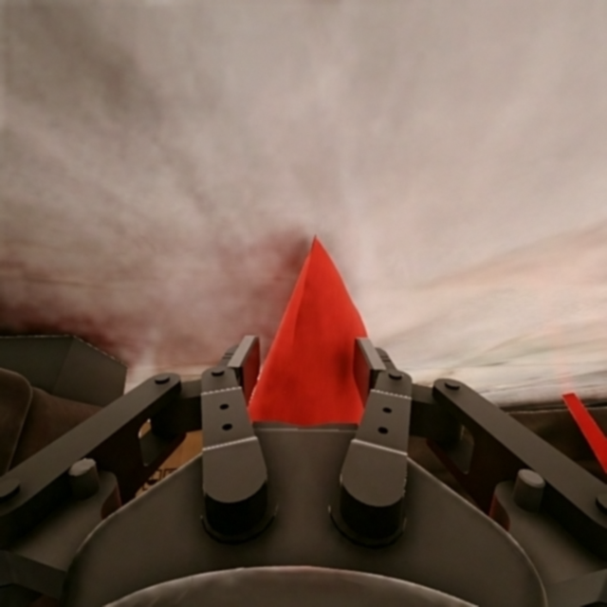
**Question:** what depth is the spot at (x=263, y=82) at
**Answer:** 0.098 metres

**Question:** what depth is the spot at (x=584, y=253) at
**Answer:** 0.202 metres

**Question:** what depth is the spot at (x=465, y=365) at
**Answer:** 0.490 metres

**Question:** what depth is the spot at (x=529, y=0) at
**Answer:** 0.083 metres

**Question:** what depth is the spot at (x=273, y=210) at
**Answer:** 0.151 metres

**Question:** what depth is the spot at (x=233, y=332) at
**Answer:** 0.301 metres

